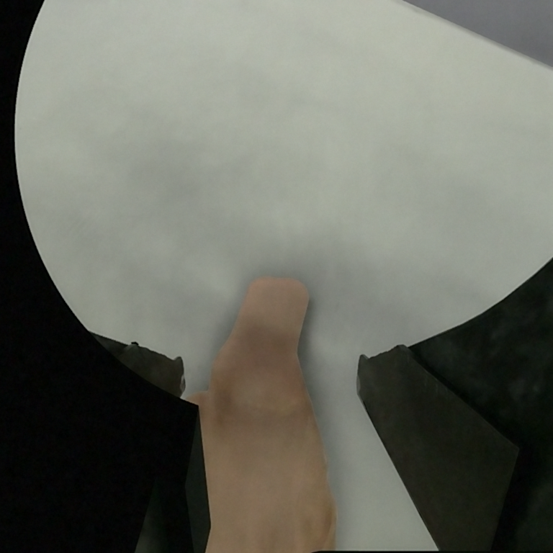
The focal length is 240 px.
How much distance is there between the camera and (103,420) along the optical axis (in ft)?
0.051

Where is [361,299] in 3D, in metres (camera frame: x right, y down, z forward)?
(0.055, 0.015, 0.156)

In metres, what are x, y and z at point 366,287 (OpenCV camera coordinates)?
(0.059, 0.007, 0.158)

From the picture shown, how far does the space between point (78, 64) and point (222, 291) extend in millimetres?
226

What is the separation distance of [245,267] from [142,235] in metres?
0.074

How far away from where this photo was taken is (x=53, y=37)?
0.203m

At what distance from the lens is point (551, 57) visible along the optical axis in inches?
8.00

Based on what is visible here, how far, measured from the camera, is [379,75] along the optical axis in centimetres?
19.8

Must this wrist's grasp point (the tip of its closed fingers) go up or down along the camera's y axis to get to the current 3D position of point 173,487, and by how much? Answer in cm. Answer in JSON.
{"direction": "up", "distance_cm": 2.3}

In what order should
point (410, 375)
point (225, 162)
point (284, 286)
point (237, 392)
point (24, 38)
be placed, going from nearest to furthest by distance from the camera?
1. point (24, 38)
2. point (410, 375)
3. point (237, 392)
4. point (284, 286)
5. point (225, 162)

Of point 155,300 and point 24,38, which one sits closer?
point 24,38

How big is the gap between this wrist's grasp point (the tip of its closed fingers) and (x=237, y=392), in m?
0.026

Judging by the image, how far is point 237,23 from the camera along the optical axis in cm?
20.9

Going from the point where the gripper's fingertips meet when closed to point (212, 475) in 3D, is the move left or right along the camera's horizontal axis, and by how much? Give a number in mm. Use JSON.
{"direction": "left", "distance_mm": 25}

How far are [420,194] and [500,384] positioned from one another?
0.166 meters

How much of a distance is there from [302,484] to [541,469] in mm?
96

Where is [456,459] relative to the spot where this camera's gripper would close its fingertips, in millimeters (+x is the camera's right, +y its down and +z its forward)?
(40, 3, -54)

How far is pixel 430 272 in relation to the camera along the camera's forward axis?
0.161m

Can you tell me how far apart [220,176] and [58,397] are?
18.1 centimetres

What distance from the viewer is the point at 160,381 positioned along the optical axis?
0.279ft

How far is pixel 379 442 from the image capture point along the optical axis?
0.452 ft

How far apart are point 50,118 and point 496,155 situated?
34.0cm

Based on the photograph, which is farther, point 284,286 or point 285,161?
point 285,161

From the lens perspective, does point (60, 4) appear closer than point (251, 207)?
No

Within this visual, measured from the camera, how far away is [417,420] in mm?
63

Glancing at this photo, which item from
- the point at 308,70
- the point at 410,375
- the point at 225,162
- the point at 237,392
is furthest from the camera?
the point at 308,70

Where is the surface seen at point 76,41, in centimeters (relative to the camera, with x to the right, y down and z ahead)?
(-16.7, -19.7, 20.2)
